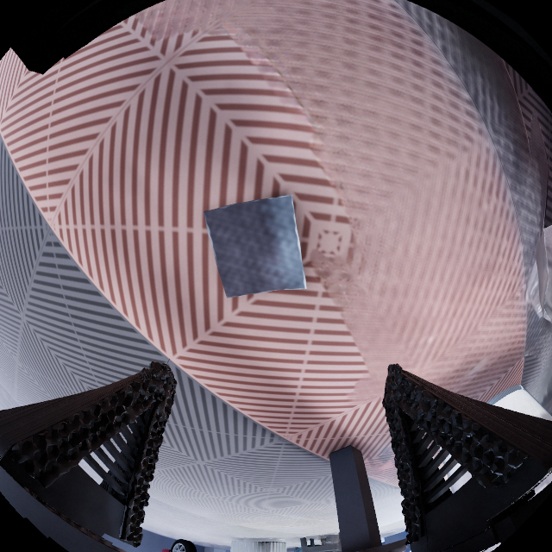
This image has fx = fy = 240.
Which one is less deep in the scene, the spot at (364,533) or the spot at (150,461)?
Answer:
the spot at (150,461)
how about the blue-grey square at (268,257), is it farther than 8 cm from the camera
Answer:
yes
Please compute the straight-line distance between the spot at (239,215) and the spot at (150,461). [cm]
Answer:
approx. 16.2 cm
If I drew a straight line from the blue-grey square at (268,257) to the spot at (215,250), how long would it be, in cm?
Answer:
approx. 4.3 cm
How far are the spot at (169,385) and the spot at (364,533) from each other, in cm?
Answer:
approx. 33.6 cm
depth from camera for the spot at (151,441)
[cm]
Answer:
approx. 6.8 cm
